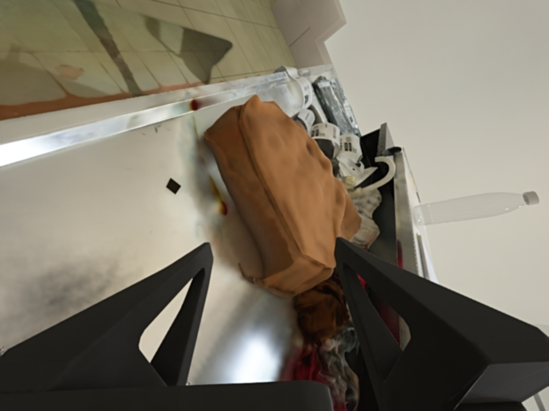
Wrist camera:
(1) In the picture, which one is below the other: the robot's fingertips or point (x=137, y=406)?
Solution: point (x=137, y=406)
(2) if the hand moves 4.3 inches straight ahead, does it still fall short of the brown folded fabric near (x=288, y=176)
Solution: yes
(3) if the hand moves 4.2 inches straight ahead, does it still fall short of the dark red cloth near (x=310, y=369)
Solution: no
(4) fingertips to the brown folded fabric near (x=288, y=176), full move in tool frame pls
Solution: right 1.1 inches, down 1.2 inches and forward 8.2 inches
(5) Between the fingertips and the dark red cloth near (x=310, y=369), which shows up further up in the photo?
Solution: the fingertips
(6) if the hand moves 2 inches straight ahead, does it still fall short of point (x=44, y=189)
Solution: yes
